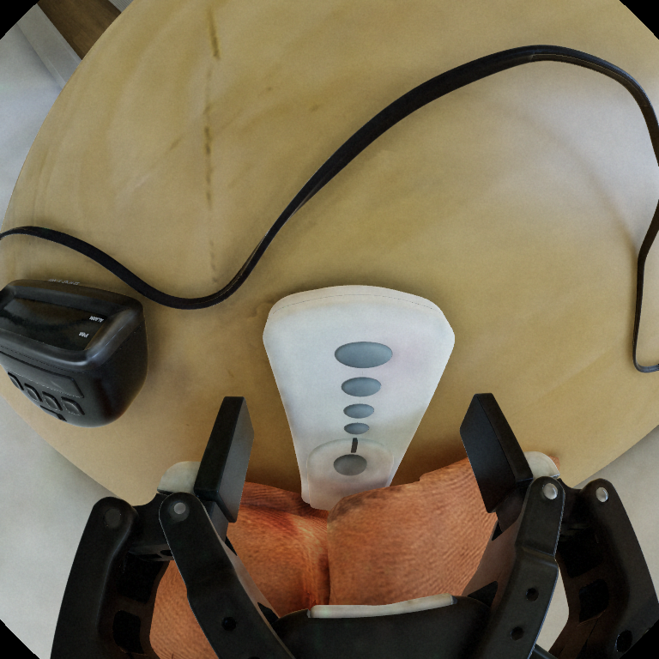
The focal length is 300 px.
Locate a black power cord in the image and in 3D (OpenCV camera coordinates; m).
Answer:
(357,141), at (0.006, -0.042, 0.058)

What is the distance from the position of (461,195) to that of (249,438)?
11.1 centimetres

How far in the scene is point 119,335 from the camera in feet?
0.304

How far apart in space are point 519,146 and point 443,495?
141 mm

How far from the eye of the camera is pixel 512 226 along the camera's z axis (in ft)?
0.309

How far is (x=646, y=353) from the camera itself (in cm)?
12.7

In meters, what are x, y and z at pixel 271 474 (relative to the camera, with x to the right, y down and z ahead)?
(-0.037, 0.092, 0.176)

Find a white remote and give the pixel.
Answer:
(346, 414)

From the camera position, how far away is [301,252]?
0.102 meters

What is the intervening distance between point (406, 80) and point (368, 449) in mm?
127

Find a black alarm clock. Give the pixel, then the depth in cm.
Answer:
[75,345], 8.5 cm

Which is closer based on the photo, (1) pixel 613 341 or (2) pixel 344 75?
(2) pixel 344 75

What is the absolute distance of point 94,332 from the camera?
92mm

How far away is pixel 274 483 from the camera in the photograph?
183 millimetres

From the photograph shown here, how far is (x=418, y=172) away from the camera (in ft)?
0.284

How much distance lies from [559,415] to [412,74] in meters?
0.202

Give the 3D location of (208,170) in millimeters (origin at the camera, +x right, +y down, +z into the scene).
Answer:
(-41, -53, 86)

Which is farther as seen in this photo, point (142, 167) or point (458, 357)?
point (458, 357)

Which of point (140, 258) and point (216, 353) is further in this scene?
point (216, 353)

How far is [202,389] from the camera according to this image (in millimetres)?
138
